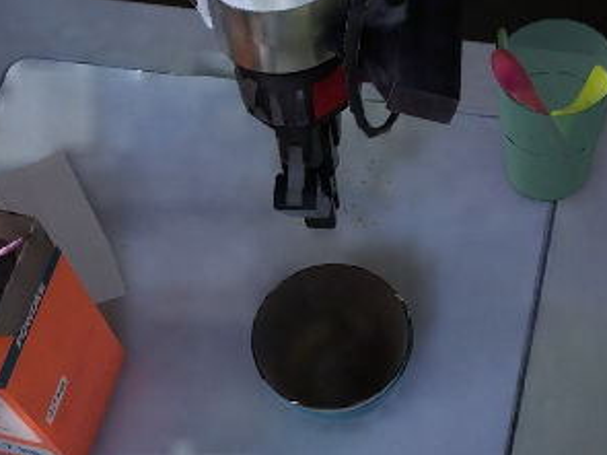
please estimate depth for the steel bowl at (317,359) Approximately 36.1 inches
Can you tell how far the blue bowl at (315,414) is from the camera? Approximately 33.7 inches
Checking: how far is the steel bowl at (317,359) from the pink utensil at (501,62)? Approximately 10.3 inches
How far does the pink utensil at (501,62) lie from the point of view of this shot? Approximately 34.1 inches
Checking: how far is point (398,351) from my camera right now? Approximately 35.2 inches
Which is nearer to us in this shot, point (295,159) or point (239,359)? Point (295,159)
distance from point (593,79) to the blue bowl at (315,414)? Approximately 12.2 inches
